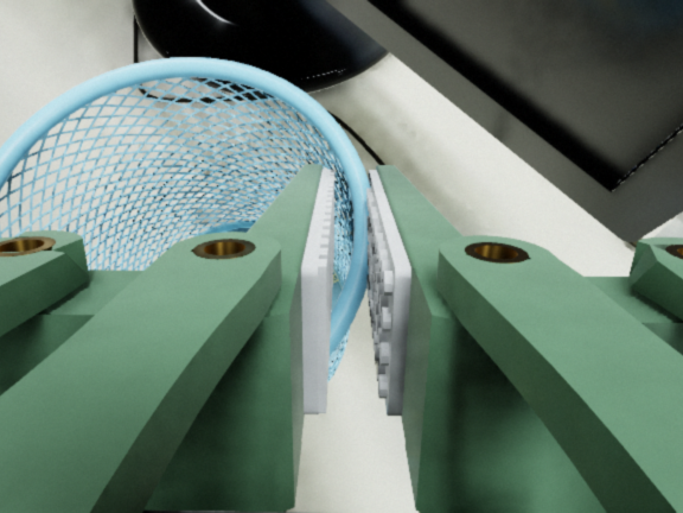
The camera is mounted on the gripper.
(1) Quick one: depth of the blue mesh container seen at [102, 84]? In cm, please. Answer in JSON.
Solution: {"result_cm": 12.0}
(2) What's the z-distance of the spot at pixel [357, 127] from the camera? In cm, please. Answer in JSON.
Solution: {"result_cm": 31.4}
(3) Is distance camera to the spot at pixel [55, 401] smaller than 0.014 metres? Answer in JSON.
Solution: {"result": false}
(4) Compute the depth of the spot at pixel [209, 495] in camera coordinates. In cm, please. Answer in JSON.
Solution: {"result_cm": 5.2}
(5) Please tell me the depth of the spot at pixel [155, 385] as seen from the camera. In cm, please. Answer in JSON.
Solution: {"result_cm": 2.7}
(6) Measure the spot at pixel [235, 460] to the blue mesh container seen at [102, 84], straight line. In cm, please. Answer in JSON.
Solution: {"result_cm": 10.5}
